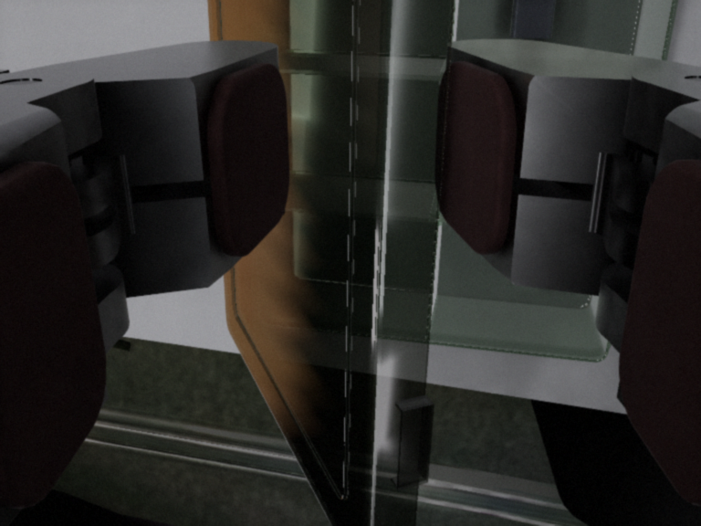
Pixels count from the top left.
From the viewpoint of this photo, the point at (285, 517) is one hundred twenty-nine centimetres away.
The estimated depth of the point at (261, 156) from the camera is twelve centimetres.
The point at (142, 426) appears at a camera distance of one hundred twenty-one centimetres.
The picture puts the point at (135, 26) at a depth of twenty-eight centimetres.
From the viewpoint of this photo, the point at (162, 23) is twenty-eight centimetres away.
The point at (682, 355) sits seven centimetres from the camera.
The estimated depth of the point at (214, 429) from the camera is one hundred twenty-one centimetres.
